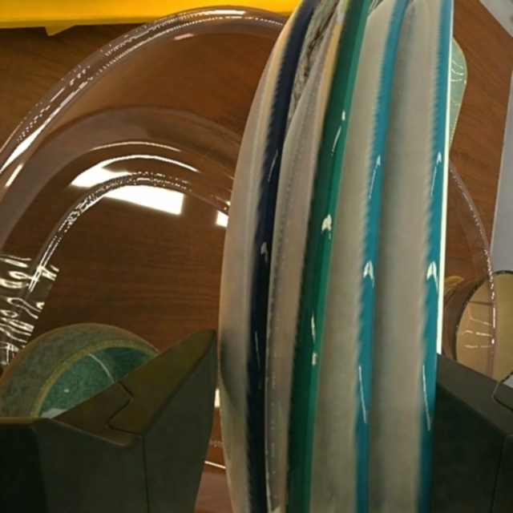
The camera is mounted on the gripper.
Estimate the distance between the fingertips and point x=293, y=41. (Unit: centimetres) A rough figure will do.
Close to 7 cm.
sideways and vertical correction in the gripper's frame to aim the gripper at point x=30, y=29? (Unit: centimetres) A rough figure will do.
Move the gripper 16 cm to the left and 10 cm up.
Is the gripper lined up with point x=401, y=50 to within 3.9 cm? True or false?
false
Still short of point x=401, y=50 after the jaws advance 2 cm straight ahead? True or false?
false
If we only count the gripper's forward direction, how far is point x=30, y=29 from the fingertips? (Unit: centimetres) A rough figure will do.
It's 25 cm.
